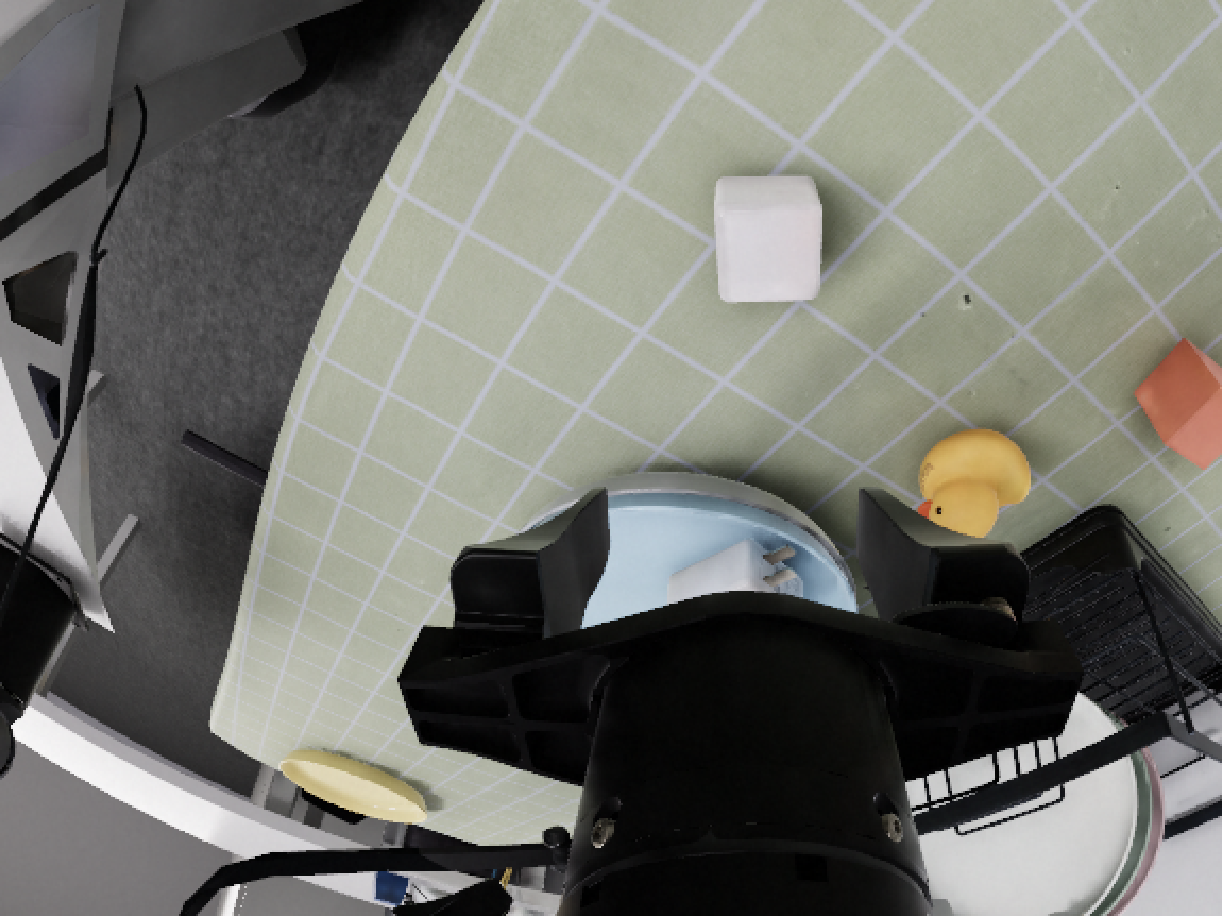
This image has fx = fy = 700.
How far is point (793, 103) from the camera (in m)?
0.207
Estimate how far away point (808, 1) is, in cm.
18.5
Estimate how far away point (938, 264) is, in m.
0.243
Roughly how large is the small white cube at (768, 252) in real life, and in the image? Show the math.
Real size ≈ 4.1 cm
Opposite edges: (768, 176), (768, 301)
Size in the image = 301 - 176 = 125 px
